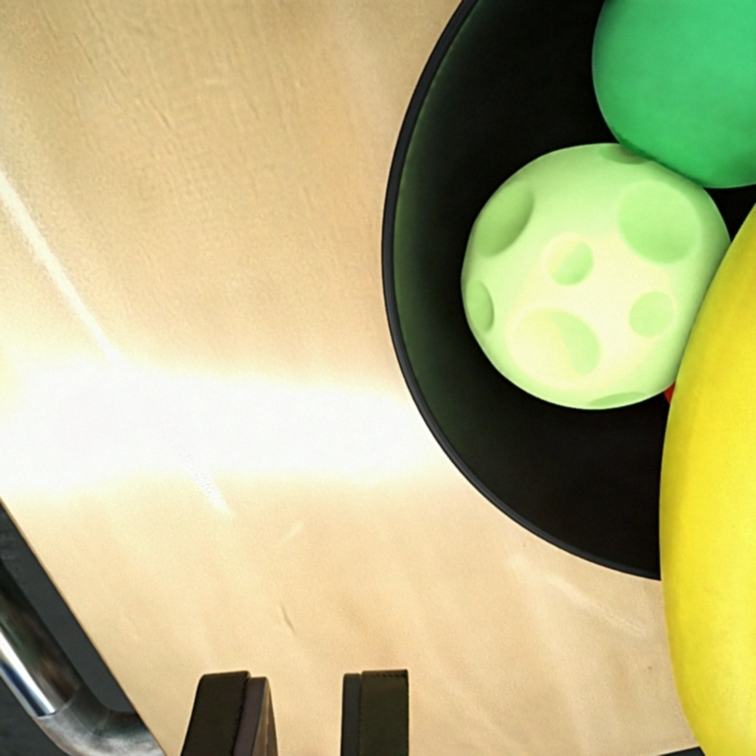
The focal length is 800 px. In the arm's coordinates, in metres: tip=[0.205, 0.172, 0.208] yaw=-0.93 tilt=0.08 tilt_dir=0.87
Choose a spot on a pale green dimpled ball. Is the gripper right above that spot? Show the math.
Pale green dimpled ball: at (610, 286)
Spot straight below the gripper: (362, 291)
Offset right in the picture ≈ 0.055 m
Offset up in the picture ≈ 0.024 m
Picture right, in the arm's axes = (cos(yaw), sin(yaw)) = (cos(-0.93), sin(-0.93)) = (0.598, -0.802)
Picture up, in the arm's axes = (-sin(yaw), cos(yaw)) = (0.802, 0.598)
Move = offset right * picture right + offset up * picture up = 0.055 * (0.598, -0.802) + 0.024 * (0.802, 0.598) = (0.052, -0.030) m
Target = tip + move = (0.205, 0.172) + (0.052, -0.030) = (0.257, 0.142) m
Length of the move = sqrt(0.052^2 + (-0.030)^2) = 0.060 m
Lined up (within 0.02 m)? 0.060 >= 0.02, so no
